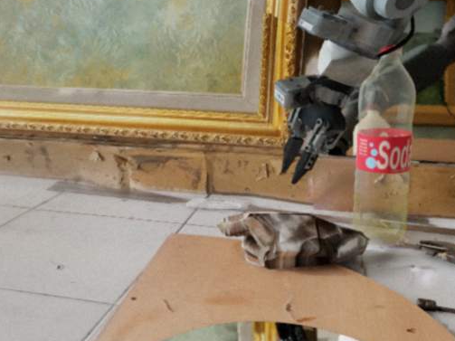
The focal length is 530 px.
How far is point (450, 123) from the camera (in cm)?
99.5
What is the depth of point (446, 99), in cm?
100.0
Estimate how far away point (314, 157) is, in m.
0.768
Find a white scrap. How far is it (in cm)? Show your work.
Location: (214, 203)
Edge pixels: (187, 203), (251, 203)
Size in pixels = 251 - 187 = 64 px
Physical size ≈ 12.7 cm
Distance from the camera = focal length * physical size / size in pixels = 530 * 12.7 / 64 = 105.2 cm
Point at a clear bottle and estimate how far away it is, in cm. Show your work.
Location: (389, 153)
Edge pixels: (379, 245), (389, 57)
Size in pixels = sqrt((389 - 379)^2 + (245 - 57)^2) = 188 px
Physical size ≈ 29.6 cm
Distance from the camera = focal length * physical size / size in pixels = 530 * 29.6 / 188 = 83.4 cm
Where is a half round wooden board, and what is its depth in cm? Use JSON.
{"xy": [193, 276], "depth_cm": 73.1}
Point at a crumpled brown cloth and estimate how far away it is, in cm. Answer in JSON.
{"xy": [317, 241], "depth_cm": 74.8}
